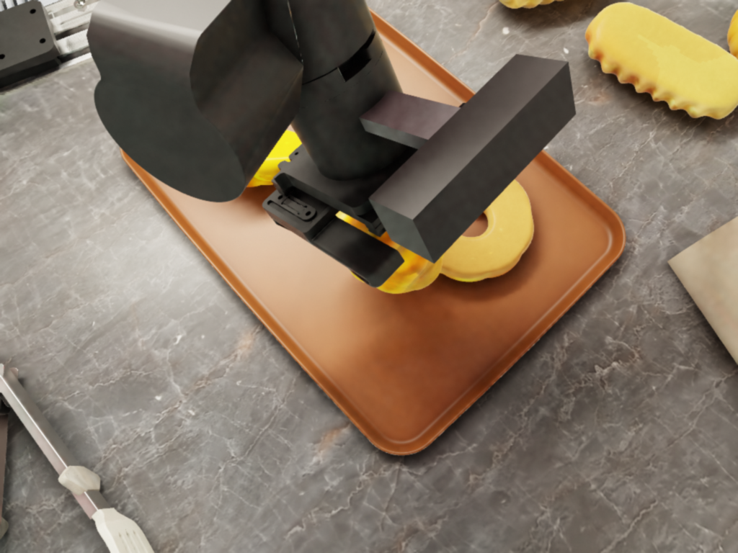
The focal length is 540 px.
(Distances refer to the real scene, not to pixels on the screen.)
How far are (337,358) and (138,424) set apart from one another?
16.0 cm

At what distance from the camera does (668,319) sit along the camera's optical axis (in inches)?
16.52

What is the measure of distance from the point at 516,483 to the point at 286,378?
18.6cm

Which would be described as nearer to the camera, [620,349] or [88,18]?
[620,349]

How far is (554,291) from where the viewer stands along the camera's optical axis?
0.428m

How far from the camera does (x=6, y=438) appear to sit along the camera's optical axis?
1.325ft

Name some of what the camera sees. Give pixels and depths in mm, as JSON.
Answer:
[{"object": "yellow fake bread", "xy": [691, 65], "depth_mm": 452}]

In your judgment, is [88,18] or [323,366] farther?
[88,18]

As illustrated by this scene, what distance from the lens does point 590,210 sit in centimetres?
44.7

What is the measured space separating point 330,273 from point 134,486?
0.709 ft

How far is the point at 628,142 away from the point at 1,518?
57.3 centimetres

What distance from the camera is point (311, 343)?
0.424m

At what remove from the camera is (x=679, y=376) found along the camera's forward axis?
1.330 feet

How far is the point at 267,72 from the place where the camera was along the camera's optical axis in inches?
7.26

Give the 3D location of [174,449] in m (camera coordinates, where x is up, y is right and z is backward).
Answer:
(-0.130, -0.146, -0.406)

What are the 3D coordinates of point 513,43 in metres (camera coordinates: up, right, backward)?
(0.220, 0.137, -0.511)

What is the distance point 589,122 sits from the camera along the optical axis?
1.574 feet

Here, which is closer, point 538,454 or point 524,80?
point 524,80
